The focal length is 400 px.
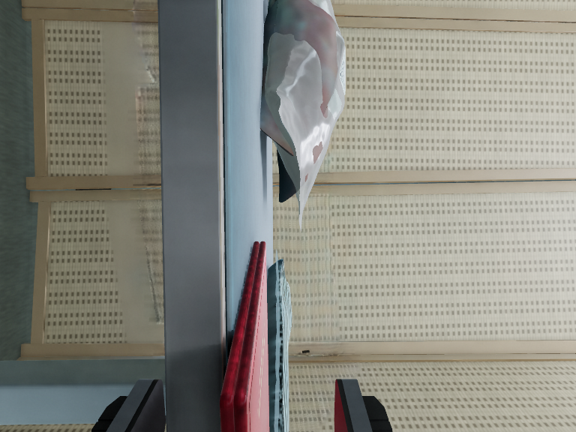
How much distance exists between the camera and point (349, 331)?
115.6 centimetres

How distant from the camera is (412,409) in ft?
3.066

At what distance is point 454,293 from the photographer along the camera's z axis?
3.845 feet

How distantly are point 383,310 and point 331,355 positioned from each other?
201 millimetres

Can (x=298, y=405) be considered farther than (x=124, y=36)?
No

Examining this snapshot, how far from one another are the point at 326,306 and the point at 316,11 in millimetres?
865

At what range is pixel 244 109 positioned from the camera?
223 millimetres

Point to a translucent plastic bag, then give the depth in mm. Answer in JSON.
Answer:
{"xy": [301, 97], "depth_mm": 406}

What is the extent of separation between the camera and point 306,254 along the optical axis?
1.169 m

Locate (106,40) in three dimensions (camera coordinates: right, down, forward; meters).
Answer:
(-0.528, -0.510, 1.155)

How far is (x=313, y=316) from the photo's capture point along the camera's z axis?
115.8cm

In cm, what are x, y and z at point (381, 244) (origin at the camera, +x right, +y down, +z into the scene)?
(27.8, 8.4, 117.9)

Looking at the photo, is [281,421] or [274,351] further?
[274,351]

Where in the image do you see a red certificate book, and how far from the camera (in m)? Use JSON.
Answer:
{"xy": [250, 350], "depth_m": 0.149}

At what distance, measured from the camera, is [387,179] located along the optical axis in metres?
1.174

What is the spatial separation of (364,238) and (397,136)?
1.050 ft

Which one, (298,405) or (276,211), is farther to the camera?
(276,211)

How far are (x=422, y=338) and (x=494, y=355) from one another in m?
0.206

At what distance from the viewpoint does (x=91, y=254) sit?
116.1 cm
